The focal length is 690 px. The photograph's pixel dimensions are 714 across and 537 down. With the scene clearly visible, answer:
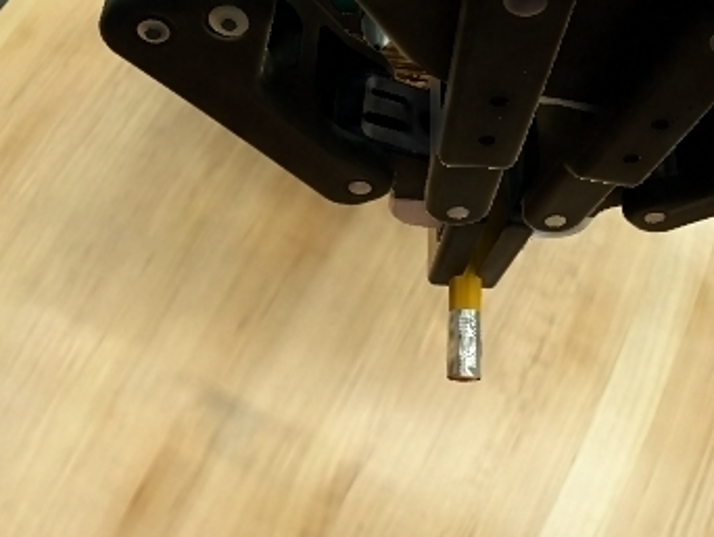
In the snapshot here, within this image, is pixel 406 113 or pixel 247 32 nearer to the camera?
pixel 247 32

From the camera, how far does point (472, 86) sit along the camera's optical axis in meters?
0.083

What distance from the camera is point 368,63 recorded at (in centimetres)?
12.0

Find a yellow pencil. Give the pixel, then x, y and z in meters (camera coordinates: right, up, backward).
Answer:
(460,287), at (0.024, -0.004, -0.155)

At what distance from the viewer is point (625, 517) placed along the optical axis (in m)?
0.266

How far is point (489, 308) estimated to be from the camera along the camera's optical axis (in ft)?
0.949

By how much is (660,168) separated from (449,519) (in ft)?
0.620

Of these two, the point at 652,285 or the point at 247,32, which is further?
the point at 652,285

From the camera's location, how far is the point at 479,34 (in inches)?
2.93

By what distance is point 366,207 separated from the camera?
299 mm

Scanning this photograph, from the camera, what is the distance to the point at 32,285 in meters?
0.280

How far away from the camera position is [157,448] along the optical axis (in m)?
0.263

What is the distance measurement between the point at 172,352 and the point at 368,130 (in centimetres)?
18.8

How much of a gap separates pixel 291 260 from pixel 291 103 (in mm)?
194

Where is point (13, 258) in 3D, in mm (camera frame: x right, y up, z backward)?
(-154, 7, -283)

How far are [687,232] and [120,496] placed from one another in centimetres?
28.4

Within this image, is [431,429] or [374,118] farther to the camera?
[431,429]

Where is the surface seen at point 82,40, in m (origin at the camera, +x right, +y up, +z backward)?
(-0.138, 0.118, -0.318)
